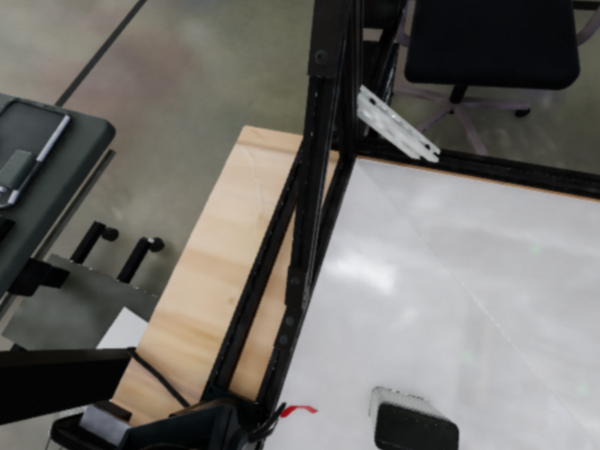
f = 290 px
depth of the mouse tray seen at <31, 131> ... 41.9 centimeters
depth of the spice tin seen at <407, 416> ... 21.1 centimeters
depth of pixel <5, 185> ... 37.8 centimeters
